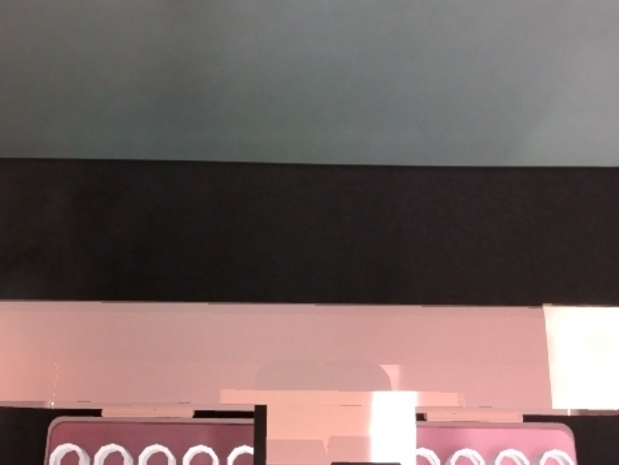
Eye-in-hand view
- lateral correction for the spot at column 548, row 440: Right.
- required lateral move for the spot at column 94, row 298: Left.
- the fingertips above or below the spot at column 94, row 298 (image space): Below.
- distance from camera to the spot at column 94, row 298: 22.2 centimeters.
